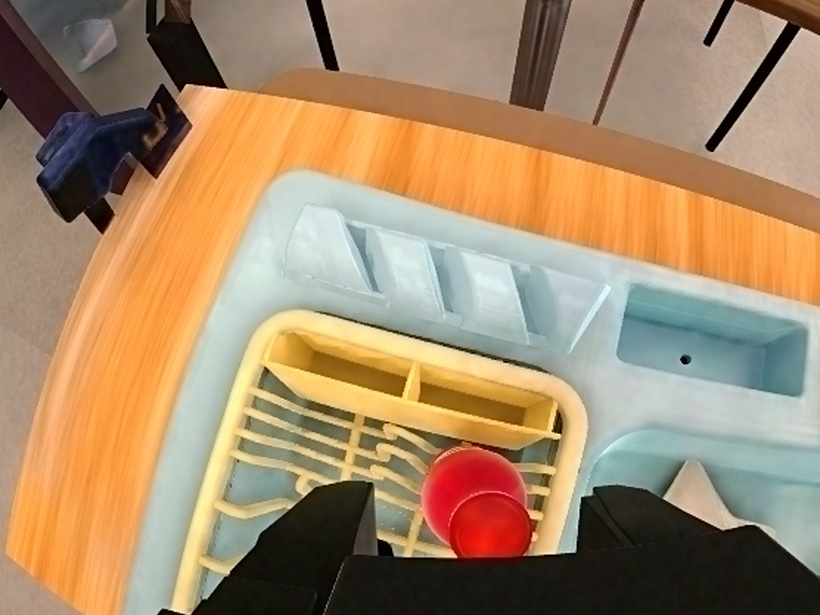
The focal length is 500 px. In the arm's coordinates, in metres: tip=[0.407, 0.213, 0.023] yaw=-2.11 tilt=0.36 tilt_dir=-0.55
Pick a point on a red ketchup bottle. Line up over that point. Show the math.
Red ketchup bottle: pixel (460, 511)
Where the gripper would land: (485, 546)
Error right in the image ≈ -0.005 m
Error up in the image ≈ 0.008 m
Image right, in the arm's axes = (cos(yaw), sin(yaw)) = (cos(-2.11), sin(-2.11)) = (-0.513, -0.858)
Image up, in the arm's axes = (-sin(yaw), cos(yaw)) = (0.858, -0.513)
Move = error right × image right + error up × image up = -0.005 × (-0.513, -0.858) + 0.008 × (0.858, -0.513) = (0.009, 0.000) m
Target = tip + move = (0.407, 0.213) + (0.009, 0.000) = (0.416, 0.213) m
Length of the move = √(0.009² + 0.000²) = 0.009 m
Already lined up (within 0.02 m)? 0.009 < 0.02, so yes
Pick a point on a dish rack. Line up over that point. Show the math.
Dish rack: pixel (289, 348)
Where the gripper would land: (485, 546)
Error right in the image ≈ -0.073 m
Error up in the image ≈ 0.060 m
Image right, in the arm's axes = (cos(yaw), sin(yaw)) = (cos(-2.11), sin(-2.11)) = (-0.513, -0.858)
Image up, in the arm's axes = (-sin(yaw), cos(yaw)) = (0.858, -0.513)
Move = error right × image right + error up × image up = -0.073 × (-0.513, -0.858) + 0.060 × (0.858, -0.513) = (0.089, 0.032) m
Target = tip + move = (0.407, 0.213) + (0.089, 0.032) = (0.496, 0.245) m
Length of the move = √(0.089² + 0.032²) = 0.095 m
Already lined up (within 0.02 m)? 0.095 ≥ 0.02, so no
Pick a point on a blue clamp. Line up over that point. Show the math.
Blue clamp: pixel (64, 179)
Where the gripper would land: (485, 546)
Error right in the image ≈ -0.243 m
Error up in the image ≈ 0.154 m
Image right, in the arm's axes = (cos(yaw), sin(yaw)) = (cos(-2.11), sin(-2.11)) = (-0.513, -0.858)
Image up, in the arm's axes = (-sin(yaw), cos(yaw)) = (0.858, -0.513)
Move = error right × image right + error up × image up = -0.243 × (-0.513, -0.858) + 0.154 × (0.858, -0.513) = (0.257, 0.129) m
Target = tip + move = (0.407, 0.213) + (0.257, 0.129) = (0.664, 0.342) m
Length of the move = √(0.257² + 0.129²) = 0.288 m
Already lined up (within 0.02 m)? 0.288 ≥ 0.02, so no
